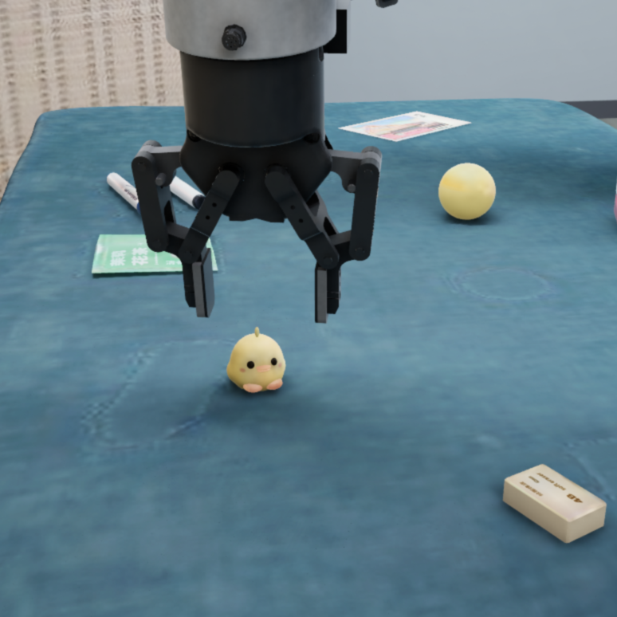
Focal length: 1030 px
Looking at the yellow ball, how wide is it? Roughly is fine. Tell me briefly. Answer: Around 5 cm, I'd say.
Looking at the small yellow toy, how wide is it? Roughly is fine. Tell me briefly. Answer: Around 4 cm, I'd say.
How long is the cream eraser block, as best you can tell? Roughly is fine. Answer in a sentence. Answer: It comes to about 5 cm.
From the cream eraser block seen at column 539, row 500, how far is the rectangular picture card seen at column 413, row 125? Roughly is fine. Tell me briefly. Answer: About 84 cm, straight-line.
What's the z-distance of the cream eraser block from the camera? Roughly is fine. Tell me briefly. Answer: Roughly 49 cm from the viewpoint.
